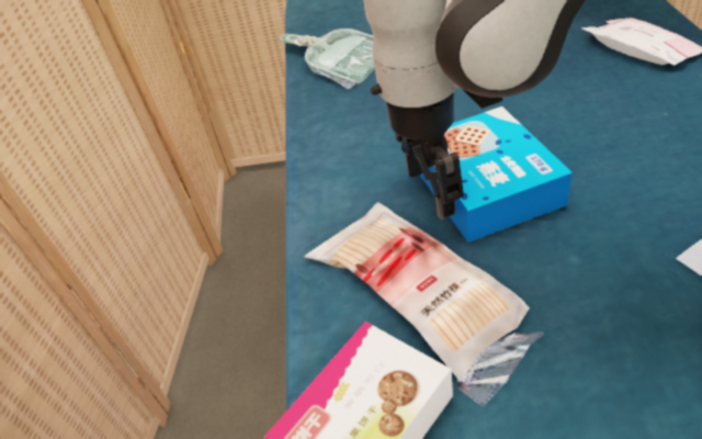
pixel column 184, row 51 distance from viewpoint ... 1.75 meters.
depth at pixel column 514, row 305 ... 0.63 meters.
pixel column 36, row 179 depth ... 1.03 meters.
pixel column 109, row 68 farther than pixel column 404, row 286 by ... 0.64 meters.
